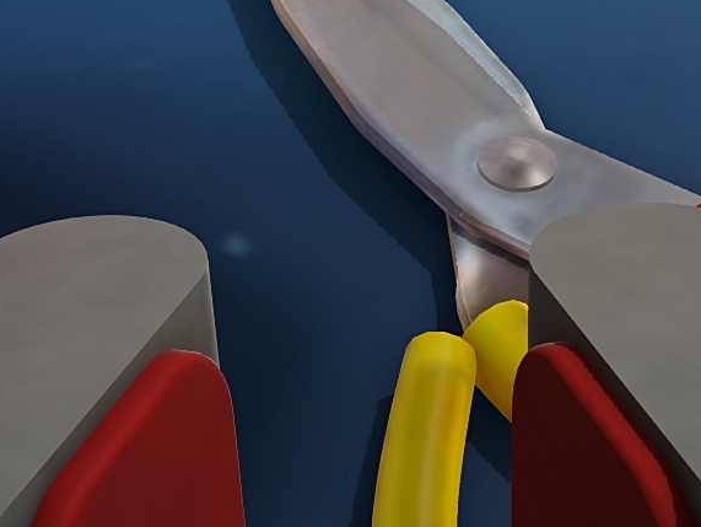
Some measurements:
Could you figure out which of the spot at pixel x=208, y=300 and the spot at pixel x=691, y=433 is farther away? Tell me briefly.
The spot at pixel x=208, y=300 lies farther out.

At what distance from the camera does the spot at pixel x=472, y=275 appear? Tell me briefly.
The depth is 187 mm.

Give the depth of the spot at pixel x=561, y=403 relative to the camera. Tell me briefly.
The spot at pixel x=561, y=403 sits about 99 mm away.

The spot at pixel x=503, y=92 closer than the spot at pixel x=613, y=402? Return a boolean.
false

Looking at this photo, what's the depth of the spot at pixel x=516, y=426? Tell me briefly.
I'd estimate 111 mm.

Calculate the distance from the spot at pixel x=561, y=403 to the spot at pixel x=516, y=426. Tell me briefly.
That's roughly 12 mm.

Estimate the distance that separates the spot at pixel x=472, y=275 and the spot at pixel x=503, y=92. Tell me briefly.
Looks like 35 mm.

